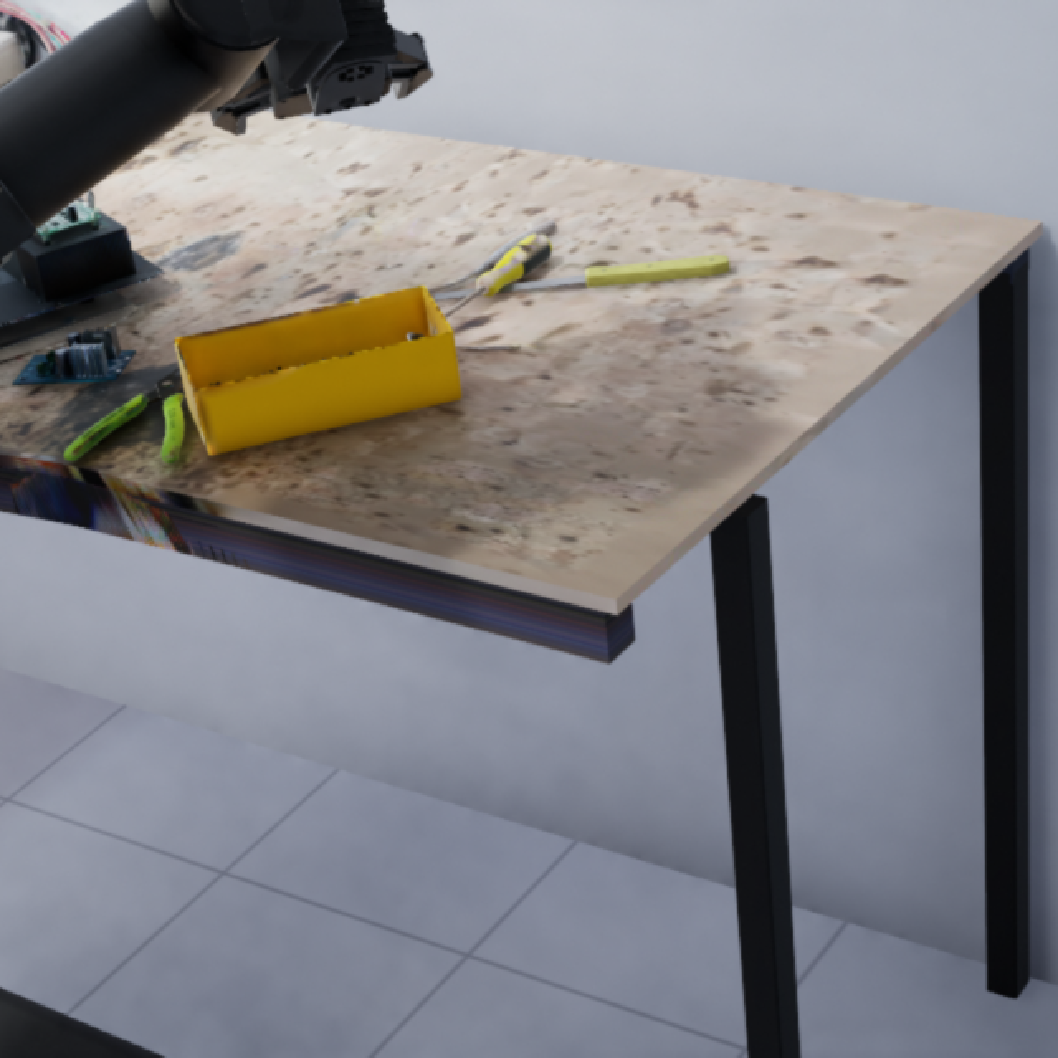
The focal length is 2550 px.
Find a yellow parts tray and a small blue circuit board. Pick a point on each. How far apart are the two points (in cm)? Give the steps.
Yellow parts tray: pixel (356, 394), depth ≈ 175.1 cm
Small blue circuit board: pixel (85, 354), depth ≈ 187.0 cm
Difference in the image plane ≈ 21.3 cm
Depth difference = 187.0 - 175.1 = 11.9 cm
Total distance = √(difference in the image plane² + depth difference²) = √(21.3² + 11.9²) = 24.4 cm
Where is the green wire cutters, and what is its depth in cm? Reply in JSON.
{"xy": [166, 392], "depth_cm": 181.8}
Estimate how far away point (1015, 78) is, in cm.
191.1
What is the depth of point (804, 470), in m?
2.199
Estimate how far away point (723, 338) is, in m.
1.826
